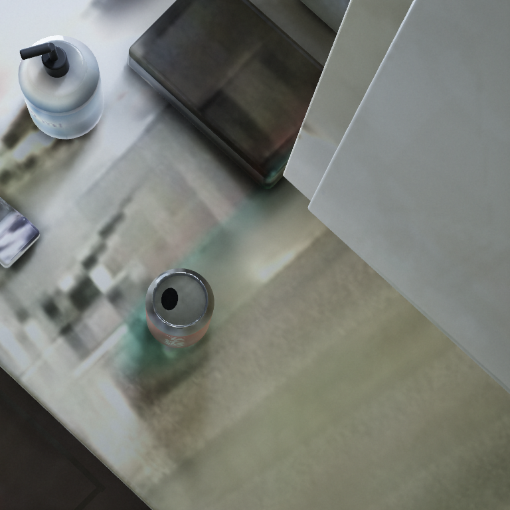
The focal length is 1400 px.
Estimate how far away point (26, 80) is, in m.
1.356
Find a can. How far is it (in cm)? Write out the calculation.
Pixel: (184, 297)
Opposite edges: (145, 308), (213, 308)
Apparent size = 213 - 145 = 68 px
Real size ≈ 6.5 cm
Distance from the camera = focal length × real size / apparent size = 1400 × 6.5 / 68 = 133.8 cm
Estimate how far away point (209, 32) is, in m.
1.448
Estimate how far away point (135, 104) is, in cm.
147.8
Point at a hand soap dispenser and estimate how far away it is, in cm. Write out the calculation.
Pixel: (68, 103)
Opposite edges: (24, 99), (100, 74)
Apparent size = √((100 - 24)² + (99 - 74)²) = 80 px
Real size ≈ 7.8 cm
Distance from the camera = focal length × real size / apparent size = 1400 × 7.8 / 80 = 136.5 cm
